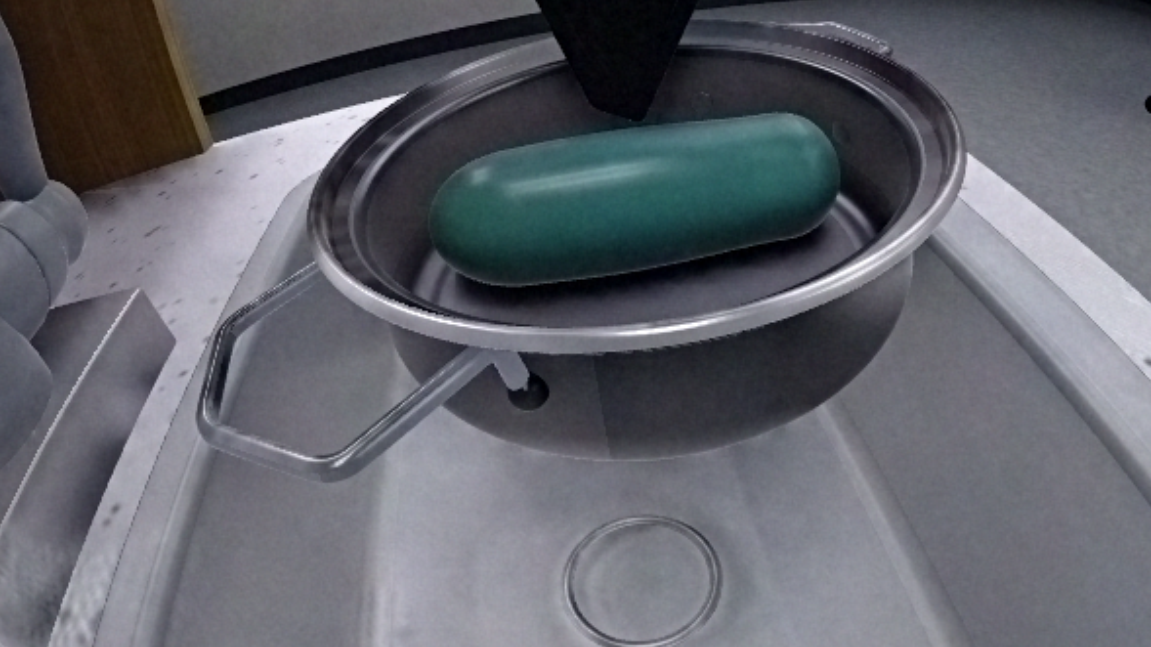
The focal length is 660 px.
Wider than 1 cm? I mean the green zucchini.
Yep.
Quick one: depth of the green zucchini in centimeters?
10 cm.
Longest side of the green zucchini — how long in centimeters?
7 cm.
